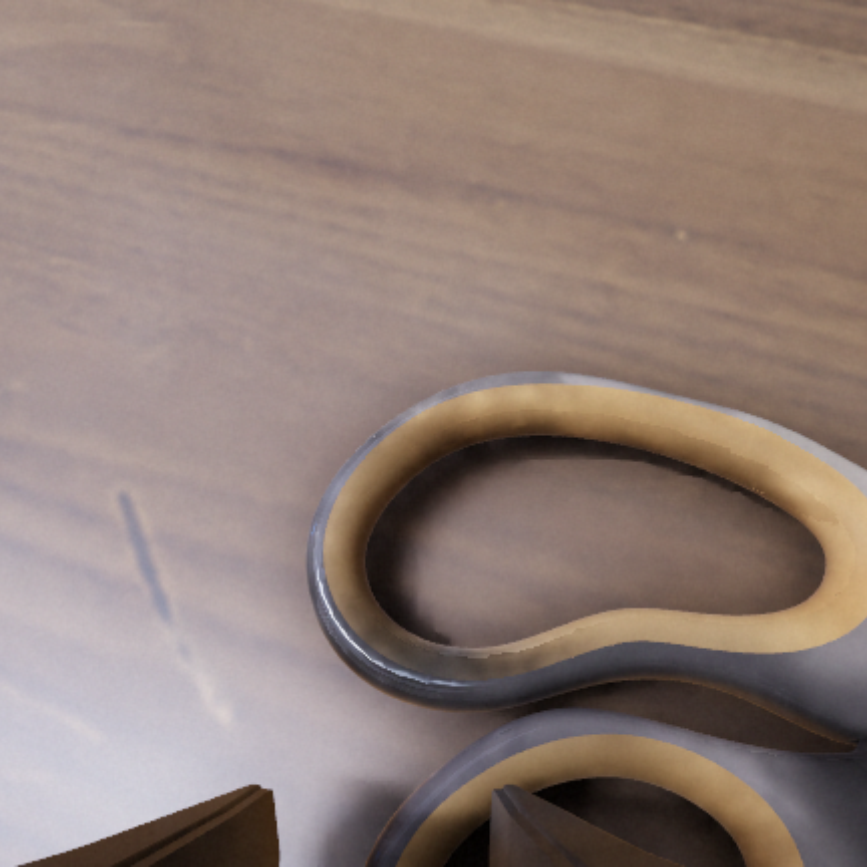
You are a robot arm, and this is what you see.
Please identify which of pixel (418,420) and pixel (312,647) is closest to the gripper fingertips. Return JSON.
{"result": "pixel (312,647)"}

